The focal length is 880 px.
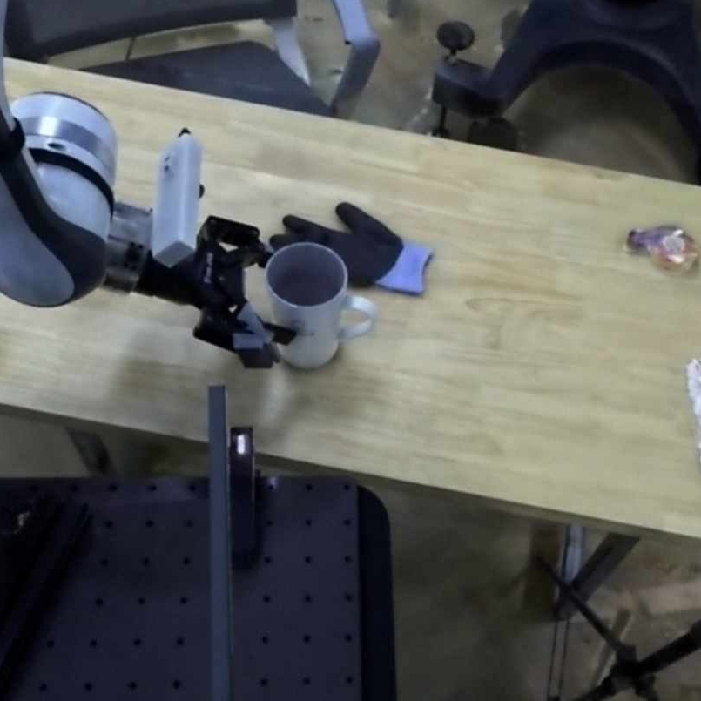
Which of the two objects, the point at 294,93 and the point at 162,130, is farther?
the point at 294,93

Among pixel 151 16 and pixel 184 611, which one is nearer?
pixel 184 611

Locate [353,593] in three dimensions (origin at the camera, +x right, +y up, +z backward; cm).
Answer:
(0.2, -18.0, -64.4)

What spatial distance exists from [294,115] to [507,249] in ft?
1.15

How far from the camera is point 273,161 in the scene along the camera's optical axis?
3.853ft

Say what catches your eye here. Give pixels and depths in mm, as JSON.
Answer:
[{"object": "small tape roll", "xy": [677, 235], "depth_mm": 1103}, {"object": "black glove", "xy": [374, 252], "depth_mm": 1075}, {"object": "white mug", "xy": [317, 299], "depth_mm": 1001}]

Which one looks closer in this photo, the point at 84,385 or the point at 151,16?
the point at 84,385

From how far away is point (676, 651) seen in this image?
97.1 cm

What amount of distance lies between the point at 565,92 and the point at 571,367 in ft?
4.86

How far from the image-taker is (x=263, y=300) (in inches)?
41.37

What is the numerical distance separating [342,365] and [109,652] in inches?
18.25

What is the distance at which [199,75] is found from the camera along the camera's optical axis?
1586 millimetres

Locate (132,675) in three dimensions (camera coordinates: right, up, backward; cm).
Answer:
(-15.1, -22.6, -60.8)

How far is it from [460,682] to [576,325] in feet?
2.40

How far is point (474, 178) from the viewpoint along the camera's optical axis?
1172 mm

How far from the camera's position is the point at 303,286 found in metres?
0.99

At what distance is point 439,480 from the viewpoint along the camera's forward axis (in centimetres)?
92.9

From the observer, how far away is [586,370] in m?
1.01
